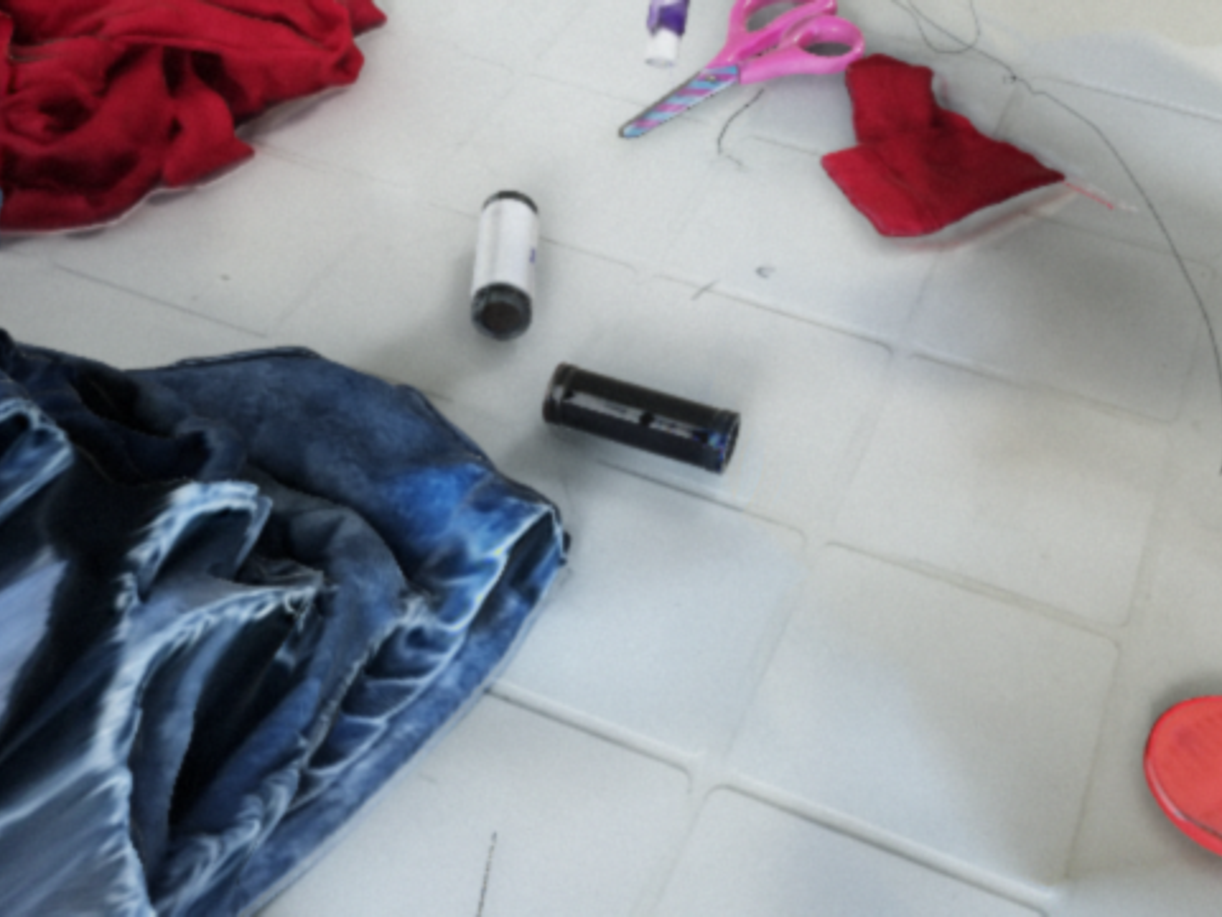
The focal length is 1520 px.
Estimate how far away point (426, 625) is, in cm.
39.4
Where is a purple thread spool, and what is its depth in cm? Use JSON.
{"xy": [668, 39], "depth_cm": 49.7}
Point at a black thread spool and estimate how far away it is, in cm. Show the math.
Pixel: (619, 419)
Endpoints: (547, 389), (735, 445)
Span in the image = sqrt((735 - 547)^2 + (445 - 389)^2) = 196 px
True span: about 5.9 cm
Depth = focal length * true span / span in the image = 1520 * 5.9 / 196 = 45.8 cm
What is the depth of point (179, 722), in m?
0.32
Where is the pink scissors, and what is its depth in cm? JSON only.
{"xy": [813, 21], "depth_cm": 63.2}
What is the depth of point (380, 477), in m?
0.40
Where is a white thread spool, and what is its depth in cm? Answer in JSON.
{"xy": [515, 271], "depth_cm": 49.3}
